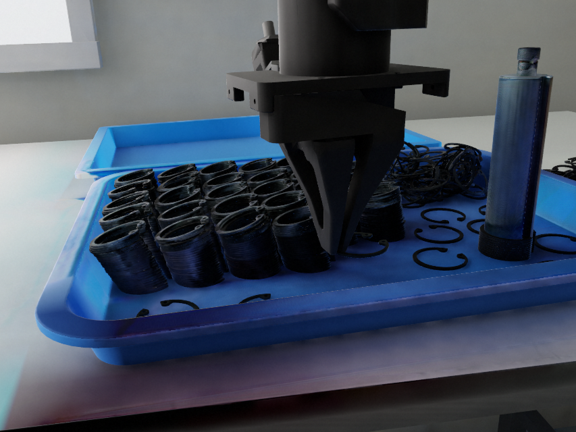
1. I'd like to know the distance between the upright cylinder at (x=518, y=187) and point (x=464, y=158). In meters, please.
0.135 m
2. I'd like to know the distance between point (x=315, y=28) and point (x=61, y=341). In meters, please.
0.182 m
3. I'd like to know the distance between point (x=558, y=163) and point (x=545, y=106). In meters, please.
0.320 m
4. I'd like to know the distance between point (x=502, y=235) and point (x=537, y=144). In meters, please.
0.063 m
